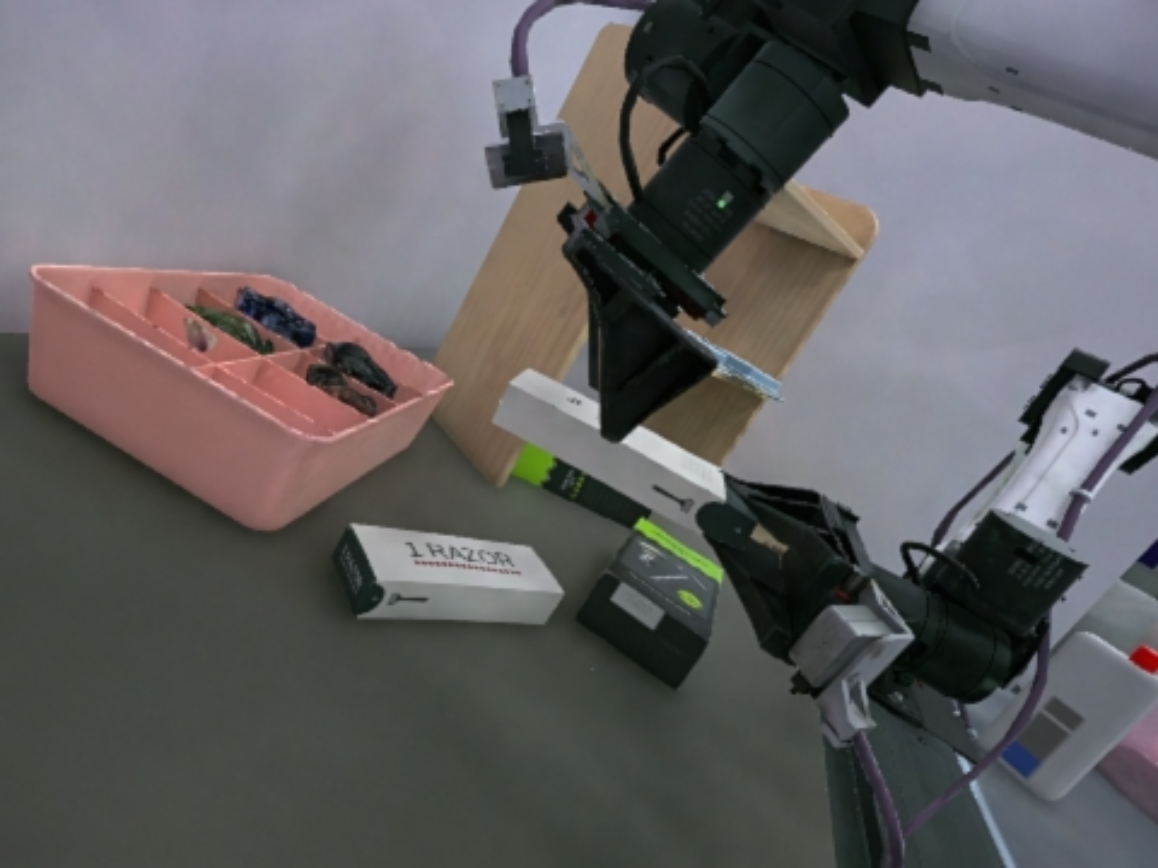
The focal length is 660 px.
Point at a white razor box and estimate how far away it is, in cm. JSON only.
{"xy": [392, 562], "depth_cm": 42.9}
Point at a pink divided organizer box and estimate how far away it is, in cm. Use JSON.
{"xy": [310, 444], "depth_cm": 41.7}
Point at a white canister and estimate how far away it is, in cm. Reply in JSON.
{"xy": [1074, 698], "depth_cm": 68.1}
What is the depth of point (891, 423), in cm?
103.3
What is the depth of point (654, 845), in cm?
37.3
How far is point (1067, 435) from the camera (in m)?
0.503
